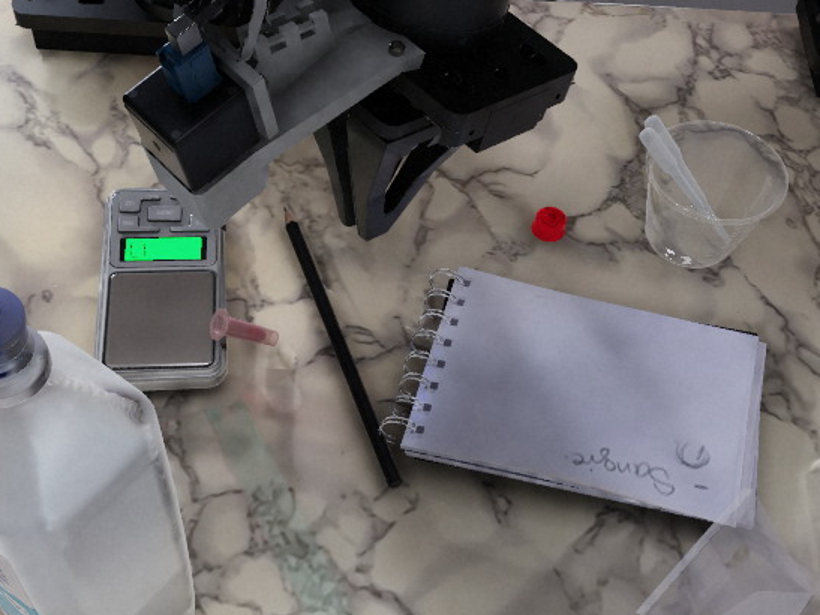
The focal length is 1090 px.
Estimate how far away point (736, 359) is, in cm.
52.3
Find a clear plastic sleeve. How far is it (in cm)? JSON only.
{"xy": [696, 605], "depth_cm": 45.3}
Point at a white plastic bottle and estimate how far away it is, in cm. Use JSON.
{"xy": [0, 468], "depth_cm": 30.3}
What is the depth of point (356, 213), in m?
0.441
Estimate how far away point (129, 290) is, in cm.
53.3
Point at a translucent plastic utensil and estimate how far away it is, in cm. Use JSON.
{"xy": [663, 132], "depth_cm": 53.9}
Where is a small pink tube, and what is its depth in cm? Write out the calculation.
Position in the image: (272, 336)
Edge pixels: (210, 323), (275, 330)
Size in the image = sqrt((275 - 210)^2 + (330 - 323)^2) = 65 px
Physical size ≈ 3.3 cm
Depth = focal length * physical size / size in the image = 1090 * 3.3 / 65 = 55.3 cm
